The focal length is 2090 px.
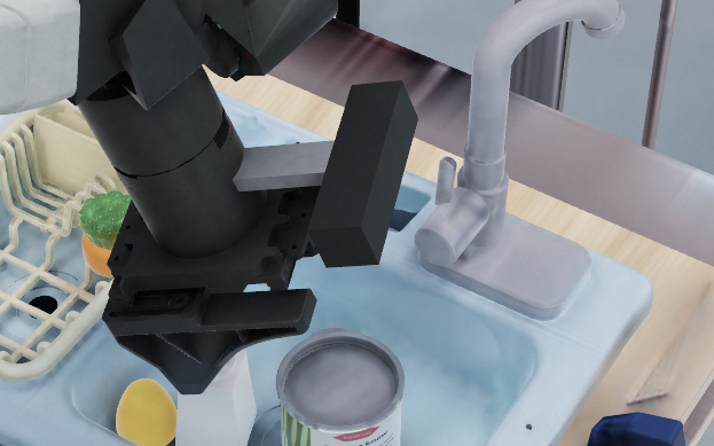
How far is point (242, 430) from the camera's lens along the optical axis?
1.098 meters

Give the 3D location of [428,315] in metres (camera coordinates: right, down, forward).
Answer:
(0.038, 0.050, 1.134)

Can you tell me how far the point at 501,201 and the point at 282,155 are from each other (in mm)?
195

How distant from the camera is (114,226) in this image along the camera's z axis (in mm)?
1139

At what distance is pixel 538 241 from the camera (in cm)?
112.9

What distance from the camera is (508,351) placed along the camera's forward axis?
111.5 cm

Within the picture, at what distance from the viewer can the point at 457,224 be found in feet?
3.545

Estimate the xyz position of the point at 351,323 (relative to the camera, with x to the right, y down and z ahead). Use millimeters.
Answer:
(-3, 56, 1163)

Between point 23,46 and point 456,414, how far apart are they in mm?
402

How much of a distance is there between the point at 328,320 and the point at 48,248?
16.4 centimetres

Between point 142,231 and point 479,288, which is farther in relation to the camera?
point 479,288

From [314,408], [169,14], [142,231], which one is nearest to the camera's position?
[169,14]

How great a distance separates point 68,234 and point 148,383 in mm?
135

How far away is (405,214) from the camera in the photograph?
118.9cm

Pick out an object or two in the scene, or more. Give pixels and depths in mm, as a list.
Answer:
- blue clamp (635, 436): 1107 mm
- grey faucet knob (448, 245): 1076 mm
- yellow dish rack (62, 125): 1193 mm
- grey faucet spout (601, 22): 1059 mm

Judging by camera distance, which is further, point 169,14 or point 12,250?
point 12,250

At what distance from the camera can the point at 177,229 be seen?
952 millimetres

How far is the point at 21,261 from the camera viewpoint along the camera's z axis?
119.1 centimetres
